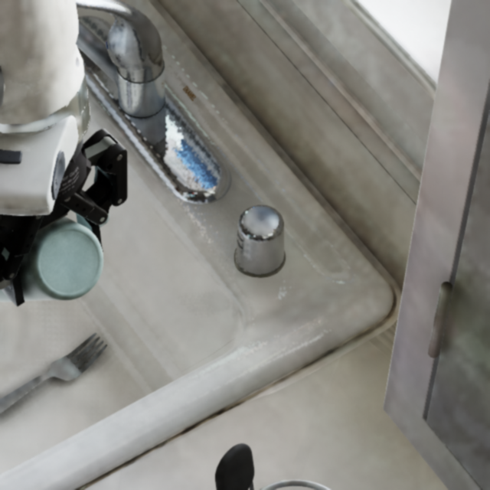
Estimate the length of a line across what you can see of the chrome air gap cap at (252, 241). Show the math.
True span ≈ 4.2 cm
Opposite edges: (236, 241), (284, 241)
Apparent span = 284 − 236 = 48 px
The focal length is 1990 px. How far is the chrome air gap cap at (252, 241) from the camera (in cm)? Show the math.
Depth = focal length × true span / apparent span = 1990 × 4.2 / 48 = 174.1 cm
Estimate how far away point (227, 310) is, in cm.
178.8
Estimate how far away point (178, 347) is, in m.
1.91
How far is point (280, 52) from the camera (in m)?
1.82
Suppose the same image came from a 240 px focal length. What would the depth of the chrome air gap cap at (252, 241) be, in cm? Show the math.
Depth = focal length × true span / apparent span = 240 × 4.2 / 48 = 21.0 cm
